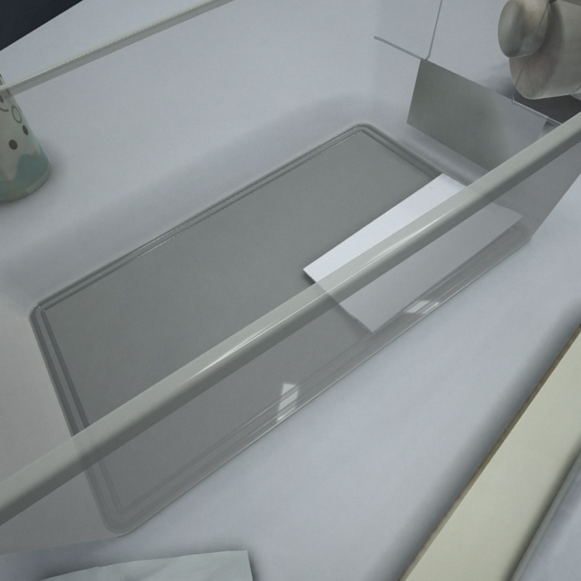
Prompt: Please compute the straight-line distance between the point at column 419, row 398 and the point at column 544, row 311. [cm]
Response: 8.7

Prompt: Guess how far the point at column 116, row 562 is from the lens. [cm]
Response: 19.0

Prompt: Given the point at column 241, row 522 and the point at column 544, row 311, return the one farther from the camera.
Response: point at column 544, row 311

Prompt: How much distance separates the camera from the point at column 350, row 375 in cm?
Response: 22.5

Prompt: distance from camera to the point at column 412, row 538 in cm?
Response: 18.0

Prompt: how about the point at column 284, row 446, is it farther than 37 centimetres from the camera
Response: nope

Prompt: depth of the point at column 419, row 398
[cm]
Response: 21.3

